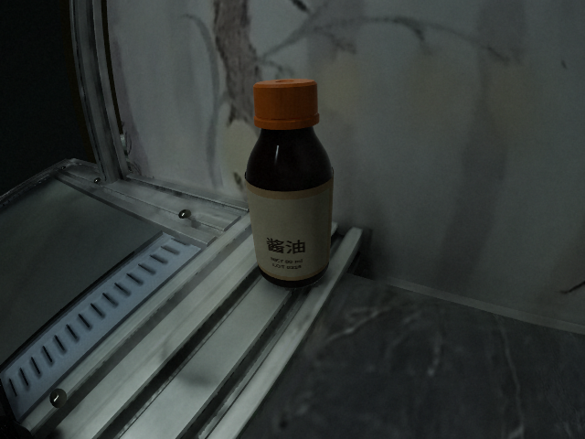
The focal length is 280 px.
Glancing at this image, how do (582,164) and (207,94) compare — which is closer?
(582,164)

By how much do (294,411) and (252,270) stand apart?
88mm

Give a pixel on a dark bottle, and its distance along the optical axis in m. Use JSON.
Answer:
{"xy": [304, 210], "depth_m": 0.119}

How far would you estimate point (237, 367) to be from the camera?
0.11m

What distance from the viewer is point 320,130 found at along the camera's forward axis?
173mm

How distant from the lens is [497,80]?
105mm

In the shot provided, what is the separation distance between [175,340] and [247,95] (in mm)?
164

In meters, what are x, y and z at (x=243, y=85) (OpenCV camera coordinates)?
(-0.035, -0.096, 0.181)

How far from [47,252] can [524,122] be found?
0.35 meters

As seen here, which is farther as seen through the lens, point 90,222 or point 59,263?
point 90,222

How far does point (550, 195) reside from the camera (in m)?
0.11

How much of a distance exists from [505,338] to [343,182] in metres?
0.14

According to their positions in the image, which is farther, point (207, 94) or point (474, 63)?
point (207, 94)

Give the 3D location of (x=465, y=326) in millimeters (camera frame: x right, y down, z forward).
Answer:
(91, 57, 120)

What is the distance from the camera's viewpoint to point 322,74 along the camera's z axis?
0.502 feet

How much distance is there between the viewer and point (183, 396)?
0.315 ft

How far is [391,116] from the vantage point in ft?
0.48

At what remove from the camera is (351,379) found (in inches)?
4.16
